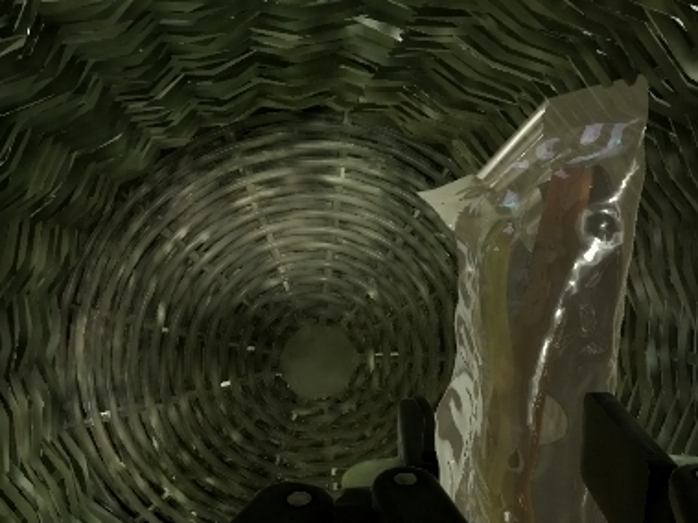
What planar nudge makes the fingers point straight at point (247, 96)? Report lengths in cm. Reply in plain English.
Relative to where the gripper currently aims, point (247, 96) lies 6.9 cm to the left and 7.9 cm up.
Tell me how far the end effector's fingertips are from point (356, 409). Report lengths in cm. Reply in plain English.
Measured from the fingertips, point (356, 409) is 9.7 cm away.
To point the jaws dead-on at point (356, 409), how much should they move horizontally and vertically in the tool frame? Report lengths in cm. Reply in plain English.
The alignment correction needed for point (356, 409) in the tool frame is 3.6 cm to the left and 3.1 cm down.
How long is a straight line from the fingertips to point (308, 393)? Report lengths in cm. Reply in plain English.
The distance separating point (308, 393) from the fingertips is 10.0 cm.
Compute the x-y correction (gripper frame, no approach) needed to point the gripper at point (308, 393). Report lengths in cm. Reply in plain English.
The alignment correction needed for point (308, 393) in the gripper's frame is 5.3 cm to the left and 2.3 cm down.
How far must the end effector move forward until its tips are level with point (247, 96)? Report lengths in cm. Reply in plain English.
Along the gripper's pointing direction, point (247, 96) lies ahead of the fingertips by 7.5 cm.
